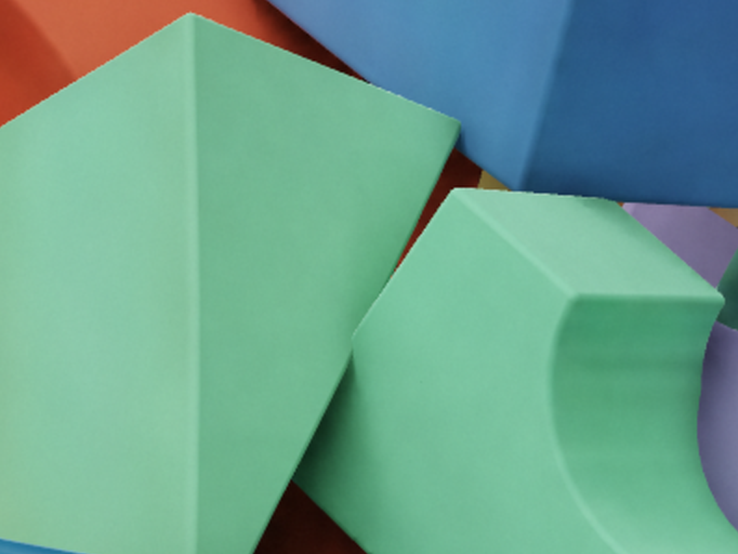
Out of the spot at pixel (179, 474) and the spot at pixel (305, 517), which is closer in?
Pretty sure it's the spot at pixel (179, 474).
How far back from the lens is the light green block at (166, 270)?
Roughly 0.354 m.
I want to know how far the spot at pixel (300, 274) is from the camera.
Around 0.360 m.
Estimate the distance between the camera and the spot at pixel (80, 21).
Somewhere near 0.419 m.
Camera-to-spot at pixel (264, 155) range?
About 0.364 m.
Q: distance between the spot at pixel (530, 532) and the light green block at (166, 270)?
Somewhere around 0.046 m.
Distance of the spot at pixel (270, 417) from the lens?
Approximately 0.349 m.
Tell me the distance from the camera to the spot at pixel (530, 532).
The depth is 0.350 m.
